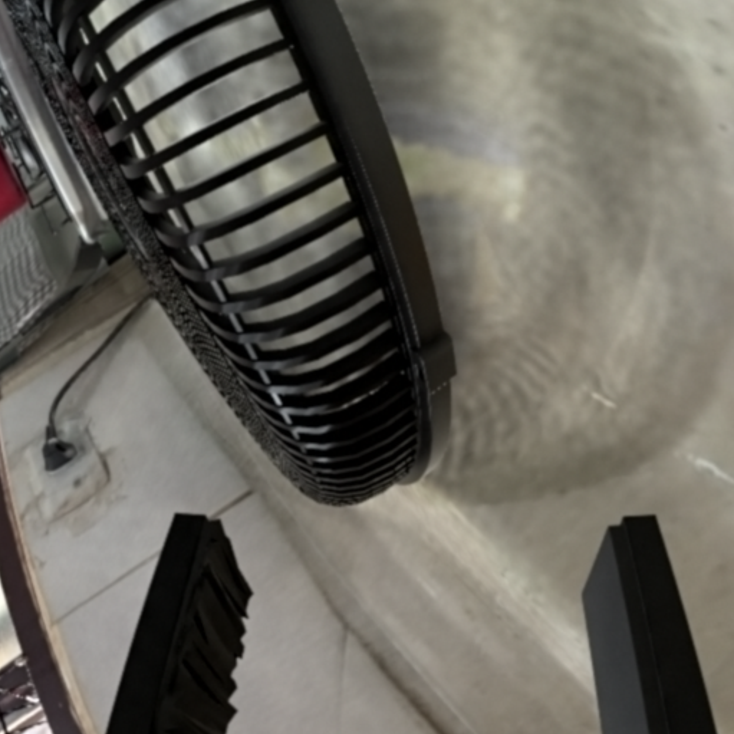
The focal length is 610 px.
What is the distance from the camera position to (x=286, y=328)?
16.0 centimetres

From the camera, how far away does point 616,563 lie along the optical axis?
0.095 m

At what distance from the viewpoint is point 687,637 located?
8.1 cm

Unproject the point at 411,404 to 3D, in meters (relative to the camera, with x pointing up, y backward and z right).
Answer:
(-0.013, -0.206, 0.015)

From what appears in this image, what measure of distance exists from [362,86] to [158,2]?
0.169ft

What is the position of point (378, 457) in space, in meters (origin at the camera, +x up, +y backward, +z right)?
(-0.033, -0.222, 0.004)

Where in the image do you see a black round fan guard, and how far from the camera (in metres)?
(391,430), 0.214 metres

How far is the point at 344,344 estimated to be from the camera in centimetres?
16.9

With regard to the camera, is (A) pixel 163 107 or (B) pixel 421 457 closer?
(A) pixel 163 107

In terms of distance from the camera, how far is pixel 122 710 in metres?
0.080

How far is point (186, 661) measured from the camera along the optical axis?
8.8 cm

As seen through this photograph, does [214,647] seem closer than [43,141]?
Yes

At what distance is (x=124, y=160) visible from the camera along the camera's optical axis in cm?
14.9

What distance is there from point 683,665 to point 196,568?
0.083 metres

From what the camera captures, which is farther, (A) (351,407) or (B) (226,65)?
(A) (351,407)

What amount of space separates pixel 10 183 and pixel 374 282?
2.245ft

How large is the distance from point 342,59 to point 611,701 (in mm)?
144

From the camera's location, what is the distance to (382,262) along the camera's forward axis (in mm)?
162
